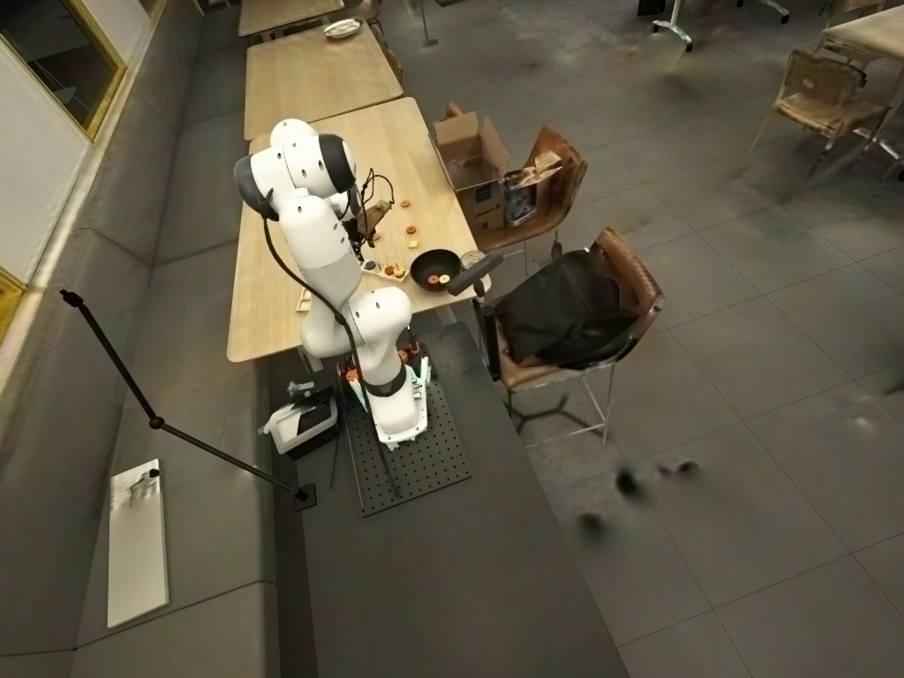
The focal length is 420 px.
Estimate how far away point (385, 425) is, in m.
1.097
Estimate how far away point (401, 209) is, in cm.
169.3
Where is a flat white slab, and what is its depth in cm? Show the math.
Pixel: (139, 548)
Opposite edges: (138, 466), (138, 617)
Size in the image = 617 - 466 = 151 px
Physical size ≈ 47.5 cm
Distance from the camera = focal length * physical size / size in the image = 420 * 47.5 / 151 = 132.1 cm
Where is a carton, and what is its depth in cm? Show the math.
Pixel: (478, 208)
Opposite edges: (456, 116), (503, 226)
Size in the image = sqrt((503 - 456)^2 + (226 - 116)^2) = 120 px
Physical size ≈ 52.3 cm
Distance from the camera = focal length * physical size / size in the image = 420 * 52.3 / 120 = 183.1 cm
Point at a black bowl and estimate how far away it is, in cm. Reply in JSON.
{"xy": [426, 265], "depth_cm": 145.1}
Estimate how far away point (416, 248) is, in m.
1.543
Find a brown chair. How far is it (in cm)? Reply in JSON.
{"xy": [513, 237], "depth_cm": 186.7}
